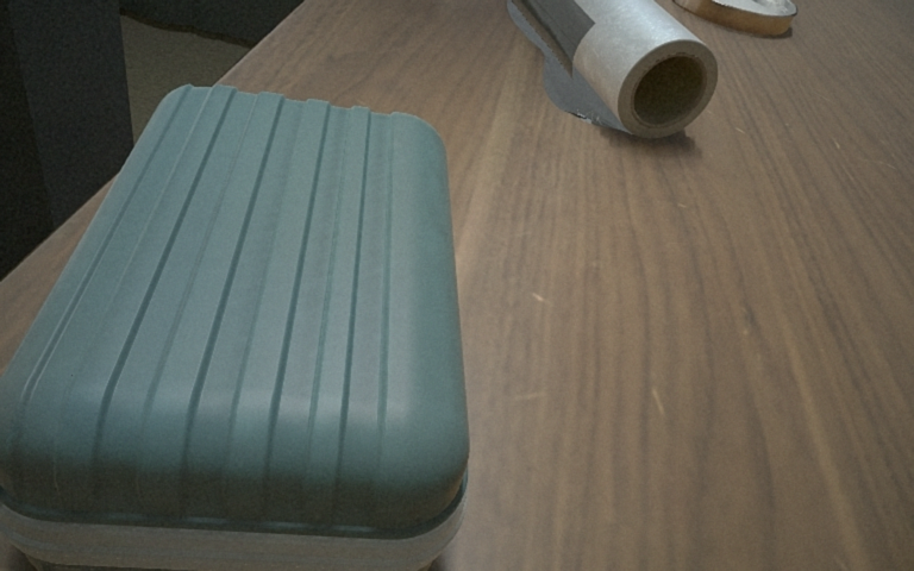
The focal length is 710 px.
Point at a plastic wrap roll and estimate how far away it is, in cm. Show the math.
Position in the image: (594, 61)
Opposite edges: (544, 68), (717, 68)
Apparent span = 717 - 544 = 173 px
Physical span ~ 7.8 cm
Distance = focal length * physical span / apparent span = 710 * 7.8 / 173 = 32.0 cm
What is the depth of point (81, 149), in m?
0.62
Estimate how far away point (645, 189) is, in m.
0.28
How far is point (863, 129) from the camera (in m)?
0.38
